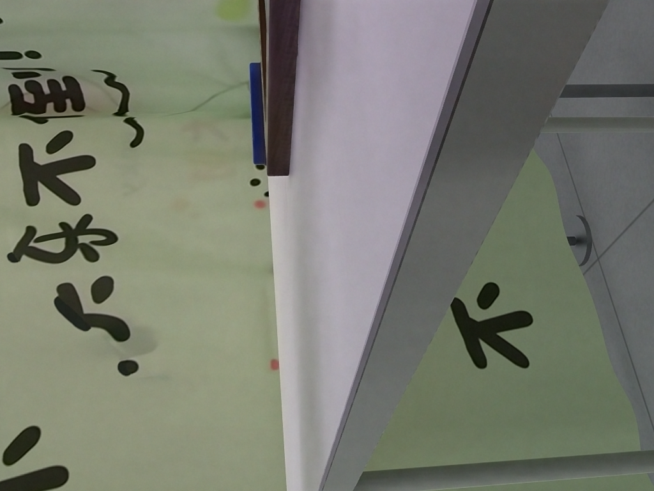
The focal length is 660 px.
The distance separating the brown framed black chalkboard @ x=271, y=22 and pixel x=277, y=9 is roughly 0.009 m.
Of pixel x=471, y=245 and the brown framed black chalkboard @ x=271, y=22, the one in front from the camera's view is pixel x=471, y=245.
Of pixel x=565, y=23 and pixel x=331, y=481, the shallower in depth is pixel x=565, y=23.
Pixel x=577, y=70 sits 1.517 m from the camera.
